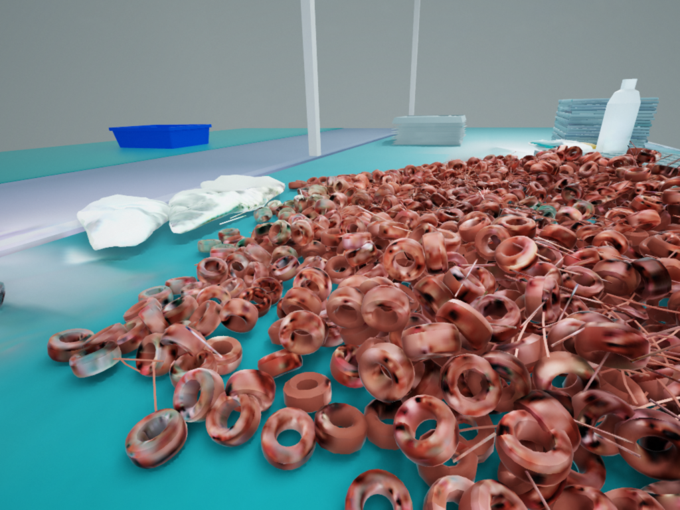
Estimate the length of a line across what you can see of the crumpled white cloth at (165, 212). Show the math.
Actual size ≈ 29.2 cm
Edges: (83, 227), (283, 191)
Size in the image = √((283 − 83)² + (227 − 191)²) = 203 px
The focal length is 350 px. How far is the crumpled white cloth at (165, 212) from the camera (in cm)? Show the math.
Distance from the camera = focal length × actual size / size in the image = 350 × 29.2 / 203 = 50.3 cm
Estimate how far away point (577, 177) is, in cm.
57.3
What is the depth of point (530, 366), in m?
0.172
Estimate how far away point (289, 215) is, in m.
0.467
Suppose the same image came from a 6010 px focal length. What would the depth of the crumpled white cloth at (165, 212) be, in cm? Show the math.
Distance from the camera = focal length × actual size / size in the image = 6010 × 29.2 / 203 = 864.5 cm
